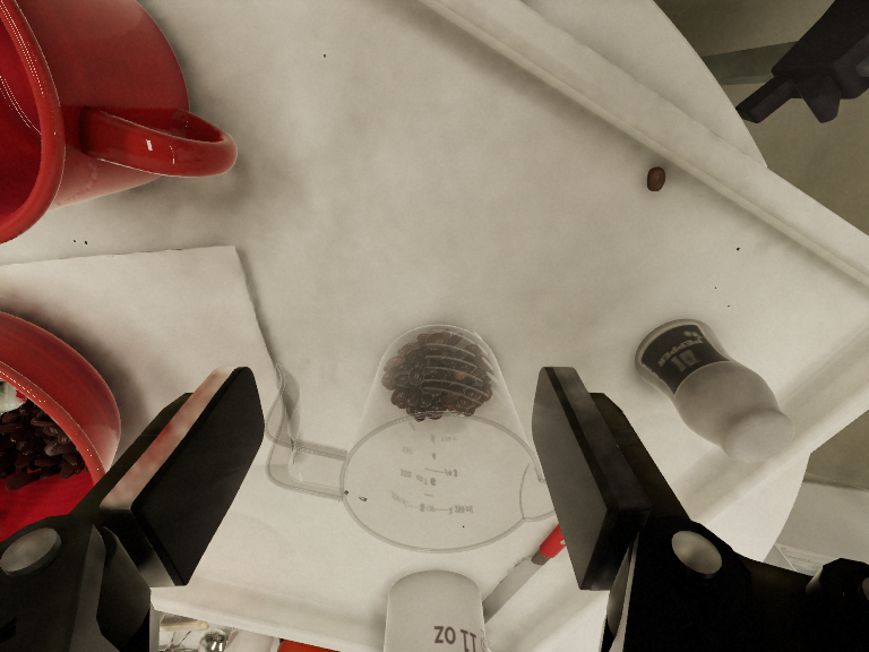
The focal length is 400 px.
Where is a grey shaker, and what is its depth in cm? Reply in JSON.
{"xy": [697, 355], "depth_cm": 19.7}
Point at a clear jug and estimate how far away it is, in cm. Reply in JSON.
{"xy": [413, 483], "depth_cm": 20.6}
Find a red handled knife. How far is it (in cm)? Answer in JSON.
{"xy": [545, 549], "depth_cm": 30.3}
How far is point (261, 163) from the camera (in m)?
0.180
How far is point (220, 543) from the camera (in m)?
0.312
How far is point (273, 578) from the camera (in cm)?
33.5
